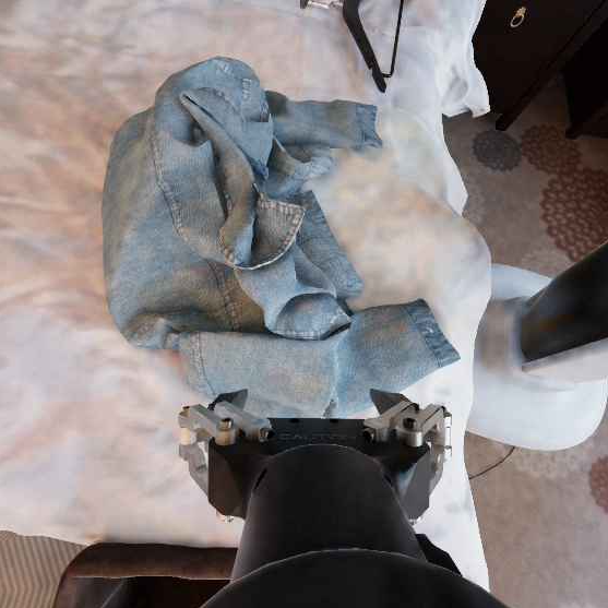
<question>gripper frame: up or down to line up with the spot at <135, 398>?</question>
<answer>In the gripper frame, pointing straight at the spot at <135, 398> requires the gripper to move down.</answer>
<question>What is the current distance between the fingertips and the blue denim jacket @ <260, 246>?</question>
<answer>About 155 mm straight-line.</answer>
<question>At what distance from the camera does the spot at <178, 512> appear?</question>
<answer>That's 325 mm.</answer>
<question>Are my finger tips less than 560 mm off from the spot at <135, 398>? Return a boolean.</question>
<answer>True</answer>
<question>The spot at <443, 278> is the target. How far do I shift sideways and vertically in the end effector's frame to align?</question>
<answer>The alignment correction needed for the spot at <443, 278> in the tool frame is 233 mm to the right and 119 mm up.</answer>
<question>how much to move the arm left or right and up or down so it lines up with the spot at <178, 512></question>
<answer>157 mm to the left and 183 mm down to line up with the spot at <178, 512>.</answer>
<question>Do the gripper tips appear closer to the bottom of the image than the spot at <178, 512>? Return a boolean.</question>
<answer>False.</answer>
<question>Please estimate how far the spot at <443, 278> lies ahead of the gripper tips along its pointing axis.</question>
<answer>Around 215 mm to go.</answer>
